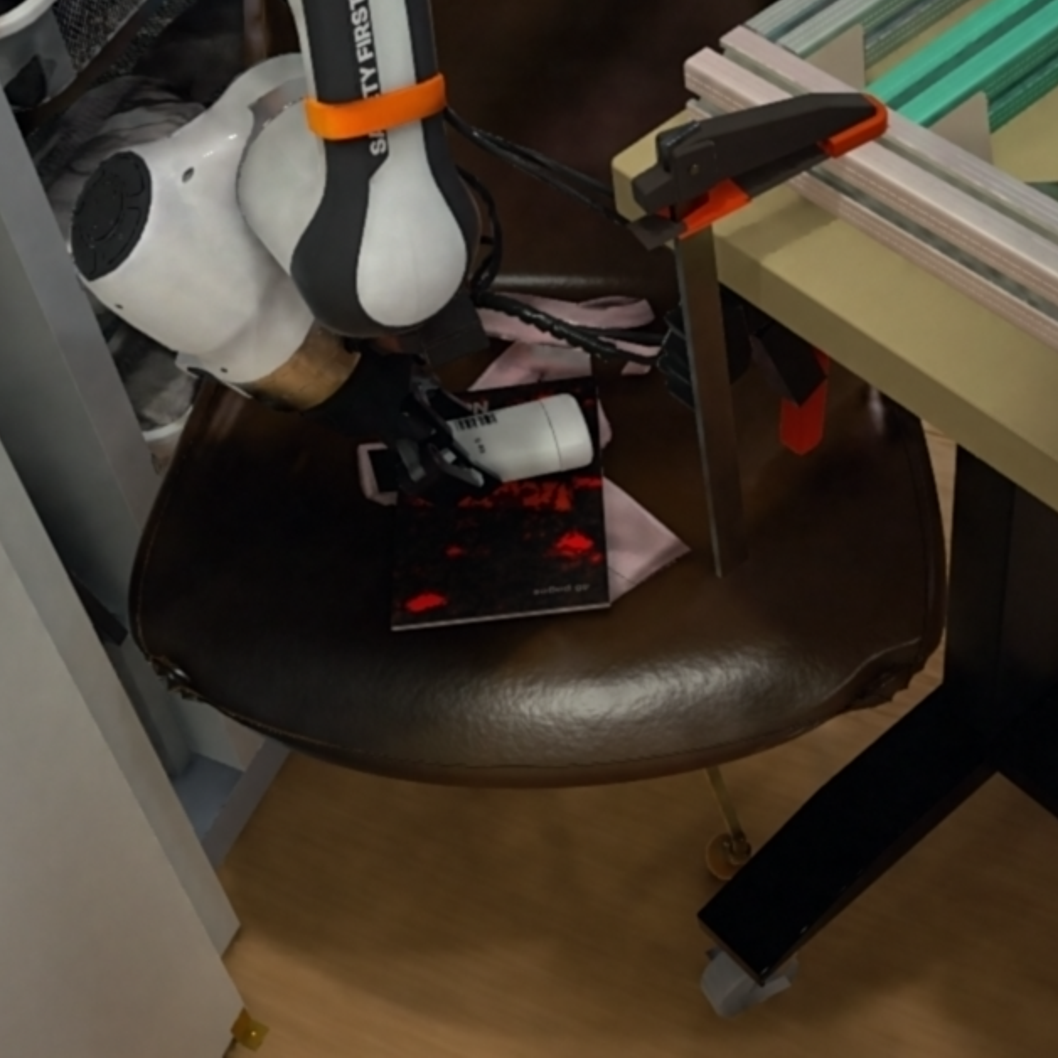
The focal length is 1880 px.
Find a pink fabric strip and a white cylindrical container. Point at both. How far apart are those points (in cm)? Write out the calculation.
Pink fabric strip: at (625, 523), depth ~ 123.4 cm
White cylindrical container: at (553, 430), depth ~ 122.6 cm
Offset in the image plane ~ 7.7 cm
Depth offset = 123.4 - 122.6 = 0.8 cm
Distance = sqrt(offset in the image plane**2 + depth offset**2) = sqrt(7.7**2 + 0.8**2) = 7.7 cm
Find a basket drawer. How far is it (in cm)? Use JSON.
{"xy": [31, 21], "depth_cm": 112.9}
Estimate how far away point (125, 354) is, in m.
1.495
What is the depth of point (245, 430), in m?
1.334
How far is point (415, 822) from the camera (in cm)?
165.4
